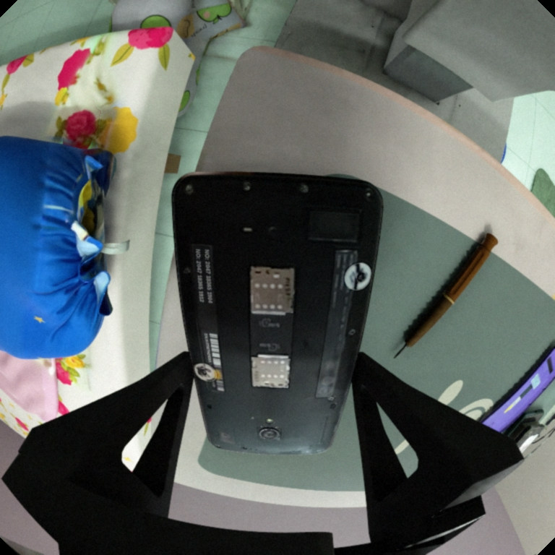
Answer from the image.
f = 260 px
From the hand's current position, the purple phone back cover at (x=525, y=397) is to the right.
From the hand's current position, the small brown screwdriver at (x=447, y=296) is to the right.
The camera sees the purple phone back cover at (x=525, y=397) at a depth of 18 centimetres.
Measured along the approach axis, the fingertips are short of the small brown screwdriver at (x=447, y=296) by 3 centimetres.
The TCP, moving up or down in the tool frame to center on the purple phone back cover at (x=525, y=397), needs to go 12 centimetres down.
